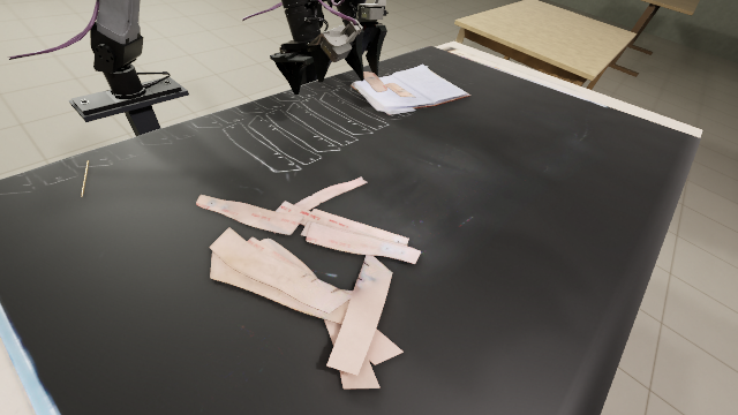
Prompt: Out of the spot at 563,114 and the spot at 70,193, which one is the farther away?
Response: spot at 563,114

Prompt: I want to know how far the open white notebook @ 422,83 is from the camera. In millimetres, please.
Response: 986

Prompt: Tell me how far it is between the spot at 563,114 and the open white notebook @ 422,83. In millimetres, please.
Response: 449

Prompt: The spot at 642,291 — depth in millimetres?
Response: 517

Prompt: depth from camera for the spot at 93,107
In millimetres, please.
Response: 682

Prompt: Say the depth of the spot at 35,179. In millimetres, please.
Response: 555

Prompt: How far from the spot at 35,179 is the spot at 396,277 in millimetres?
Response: 661

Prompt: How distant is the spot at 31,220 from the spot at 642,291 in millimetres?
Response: 996

